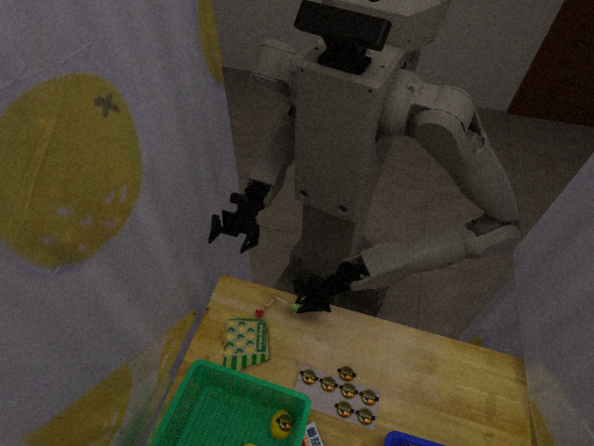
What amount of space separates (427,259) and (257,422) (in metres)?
0.649

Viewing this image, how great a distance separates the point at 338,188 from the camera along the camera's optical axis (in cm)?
100.2

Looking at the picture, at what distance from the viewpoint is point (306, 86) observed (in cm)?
82.3

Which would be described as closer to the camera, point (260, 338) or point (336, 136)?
point (336, 136)

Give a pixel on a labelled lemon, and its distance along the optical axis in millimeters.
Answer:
[279, 427], 1011 millimeters

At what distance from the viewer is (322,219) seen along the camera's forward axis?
4.037ft

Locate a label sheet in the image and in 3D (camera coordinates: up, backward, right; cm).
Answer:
[351,401], at (-51.2, -111.1, 15.5)

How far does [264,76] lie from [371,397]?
3.048ft

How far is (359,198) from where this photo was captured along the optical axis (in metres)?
1.034

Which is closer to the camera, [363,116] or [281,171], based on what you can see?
[363,116]

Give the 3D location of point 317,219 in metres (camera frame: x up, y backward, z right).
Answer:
(0.011, -1.245, 0.065)

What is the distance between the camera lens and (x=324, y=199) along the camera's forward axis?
3.482 ft

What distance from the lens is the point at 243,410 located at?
108.7 centimetres

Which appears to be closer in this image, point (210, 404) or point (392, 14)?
point (392, 14)

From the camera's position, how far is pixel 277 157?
1.221 metres

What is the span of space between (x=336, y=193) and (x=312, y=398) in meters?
0.594

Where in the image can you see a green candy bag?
[239,346]

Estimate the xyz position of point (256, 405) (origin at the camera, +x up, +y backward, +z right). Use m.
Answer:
(-0.517, -1.096, -0.116)

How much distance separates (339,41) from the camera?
720 mm

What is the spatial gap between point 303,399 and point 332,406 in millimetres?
137
